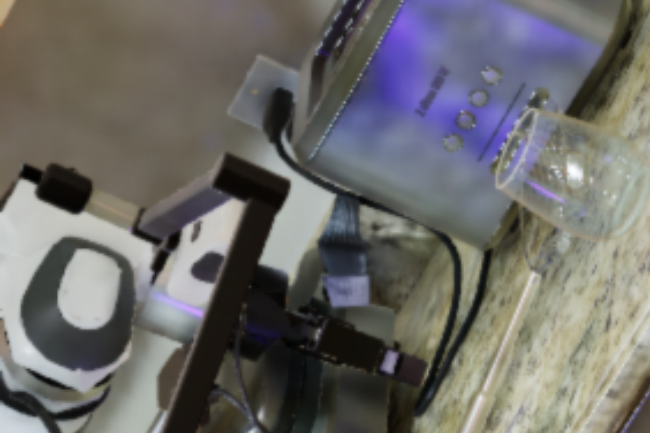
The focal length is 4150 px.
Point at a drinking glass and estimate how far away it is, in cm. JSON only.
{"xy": [609, 185], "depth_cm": 308.3}
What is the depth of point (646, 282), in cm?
302.9
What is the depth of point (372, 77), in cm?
335.3
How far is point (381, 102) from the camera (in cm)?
336.5
